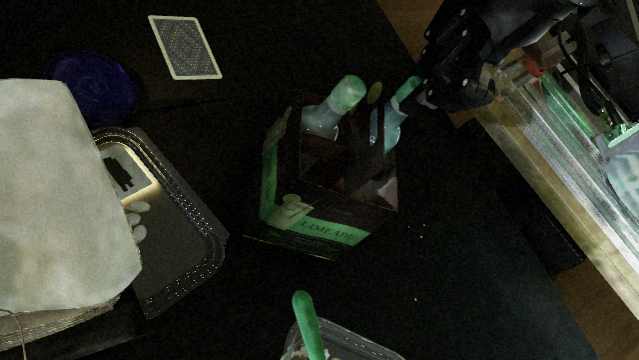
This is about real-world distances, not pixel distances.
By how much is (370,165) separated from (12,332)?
1.020 feet

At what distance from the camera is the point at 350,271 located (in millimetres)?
708

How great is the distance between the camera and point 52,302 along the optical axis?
1.438 feet

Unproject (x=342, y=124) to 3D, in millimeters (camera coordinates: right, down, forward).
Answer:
(24, -56, 661)

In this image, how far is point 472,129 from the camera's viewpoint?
214.5 centimetres

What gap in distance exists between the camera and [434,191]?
85.4 cm

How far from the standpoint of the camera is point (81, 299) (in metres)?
0.458

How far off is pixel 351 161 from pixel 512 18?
200 mm

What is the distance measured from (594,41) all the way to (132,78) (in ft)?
2.892

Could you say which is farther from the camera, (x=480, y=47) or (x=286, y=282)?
(x=286, y=282)

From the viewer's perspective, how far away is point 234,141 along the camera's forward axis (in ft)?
2.334

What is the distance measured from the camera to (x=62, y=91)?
52.0cm

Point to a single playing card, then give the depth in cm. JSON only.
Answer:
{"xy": [186, 52], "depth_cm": 73.7}

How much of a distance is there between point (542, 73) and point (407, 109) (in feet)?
1.493

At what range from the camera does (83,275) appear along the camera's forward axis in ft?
1.533

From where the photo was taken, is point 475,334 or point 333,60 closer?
point 475,334

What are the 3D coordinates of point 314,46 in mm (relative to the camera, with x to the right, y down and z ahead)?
(-7, -177, 871)

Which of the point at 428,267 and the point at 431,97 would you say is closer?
the point at 431,97
